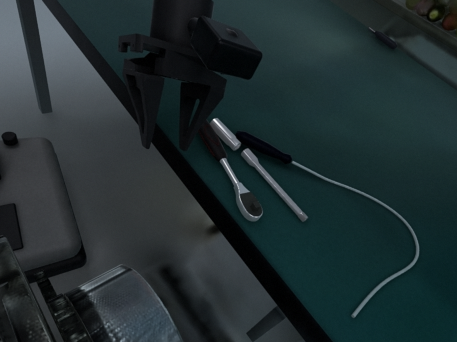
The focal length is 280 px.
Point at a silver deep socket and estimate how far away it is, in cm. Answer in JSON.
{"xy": [226, 135], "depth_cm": 47.5}
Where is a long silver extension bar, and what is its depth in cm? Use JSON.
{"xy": [302, 216], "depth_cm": 42.8}
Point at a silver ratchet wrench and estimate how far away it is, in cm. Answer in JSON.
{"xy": [250, 204], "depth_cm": 40.1}
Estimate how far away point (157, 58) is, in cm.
25.8
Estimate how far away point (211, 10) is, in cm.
26.4
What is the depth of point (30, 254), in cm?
75.3
